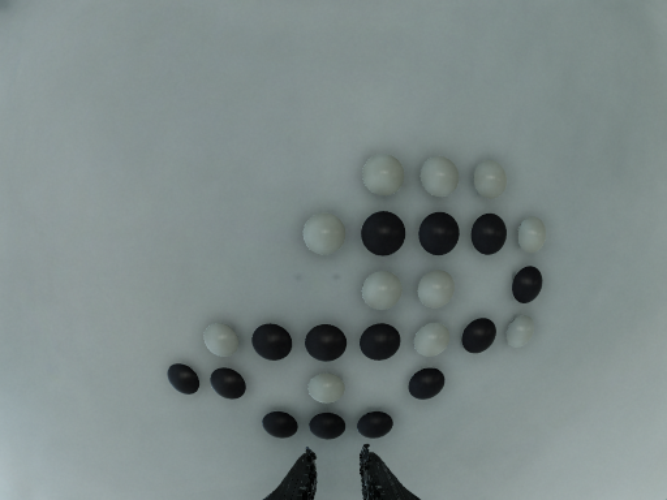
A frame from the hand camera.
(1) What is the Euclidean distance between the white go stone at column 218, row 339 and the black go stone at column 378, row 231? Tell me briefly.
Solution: That's roughly 8.3 centimetres.
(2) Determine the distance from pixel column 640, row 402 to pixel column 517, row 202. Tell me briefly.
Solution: roughly 21.9 centimetres
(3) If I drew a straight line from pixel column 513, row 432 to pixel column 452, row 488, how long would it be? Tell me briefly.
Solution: Close to 5.4 centimetres.
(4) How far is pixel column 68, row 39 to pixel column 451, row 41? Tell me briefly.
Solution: Around 21.1 centimetres.
